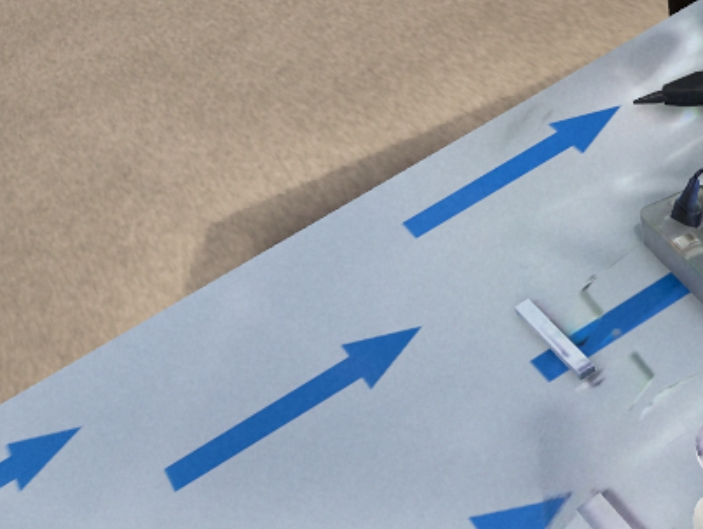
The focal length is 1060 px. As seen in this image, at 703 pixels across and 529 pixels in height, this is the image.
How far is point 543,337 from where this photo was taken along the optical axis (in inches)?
37.47

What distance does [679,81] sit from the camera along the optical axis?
3.643 feet

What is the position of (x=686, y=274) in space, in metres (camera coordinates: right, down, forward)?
(0.299, 0.009, 0.937)

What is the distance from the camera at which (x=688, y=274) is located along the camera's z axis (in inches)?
36.72

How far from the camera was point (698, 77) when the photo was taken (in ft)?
3.628

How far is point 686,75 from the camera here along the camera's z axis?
1.115 meters

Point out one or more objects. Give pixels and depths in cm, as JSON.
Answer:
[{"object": "gray power strip", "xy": [679, 243], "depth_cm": 93.3}]

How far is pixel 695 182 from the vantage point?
0.921m

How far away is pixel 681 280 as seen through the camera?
0.954 meters

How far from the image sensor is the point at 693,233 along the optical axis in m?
0.940
